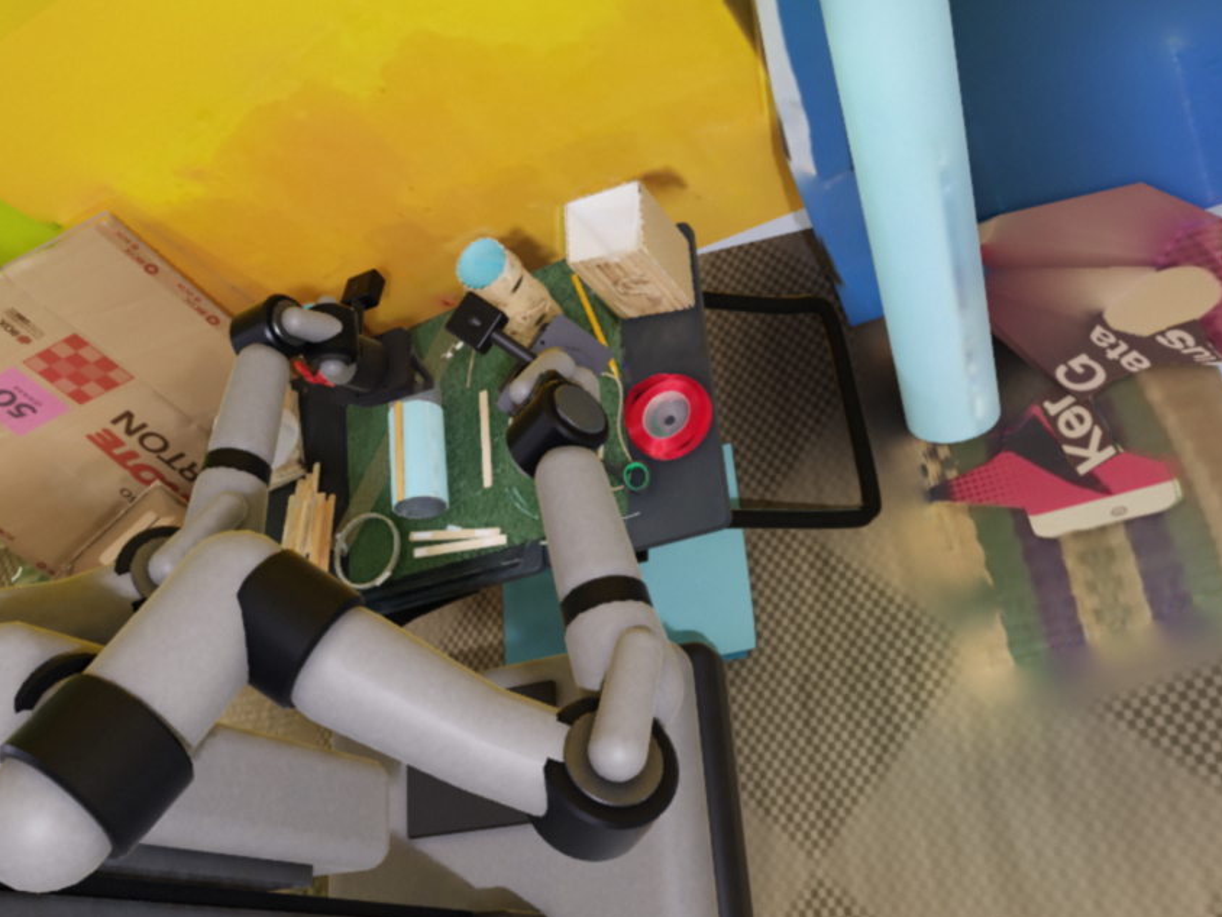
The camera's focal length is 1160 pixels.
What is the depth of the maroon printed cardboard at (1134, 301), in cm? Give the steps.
True size ≈ 19.6 cm
Endpoints: (1111, 190), (1148, 367)
Apparent size = sqrt((1148 - 1111)^2 + (367 - 190)^2) = 181 px
Depth = focal length * true size / apparent size = 1160 * 19.6 / 181 = 125.6 cm
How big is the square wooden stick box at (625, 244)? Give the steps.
True size ≈ 15.6 cm
Endpoints: (616, 185), (638, 317)
Apparent size = sqrt((638 - 616)^2 + (317 - 185)^2) = 134 px
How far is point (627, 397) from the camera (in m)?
1.295
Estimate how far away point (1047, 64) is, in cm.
117.6
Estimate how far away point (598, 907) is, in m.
1.160
